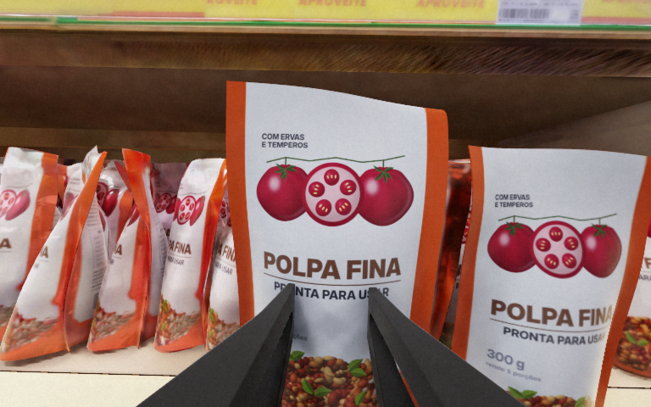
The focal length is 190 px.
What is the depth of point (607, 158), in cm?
10.7
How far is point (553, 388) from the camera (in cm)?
10.5
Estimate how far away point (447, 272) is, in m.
0.147
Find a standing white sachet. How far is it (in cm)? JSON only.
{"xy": [193, 275], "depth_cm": 17.5}
